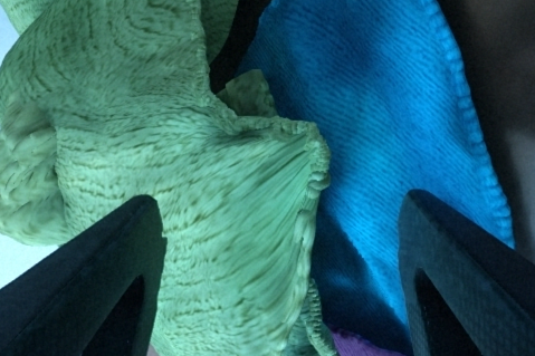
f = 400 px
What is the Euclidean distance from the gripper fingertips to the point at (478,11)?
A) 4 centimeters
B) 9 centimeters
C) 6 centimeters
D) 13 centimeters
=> C)
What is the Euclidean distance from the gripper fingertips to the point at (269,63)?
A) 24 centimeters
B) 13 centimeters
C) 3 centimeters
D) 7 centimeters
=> D)
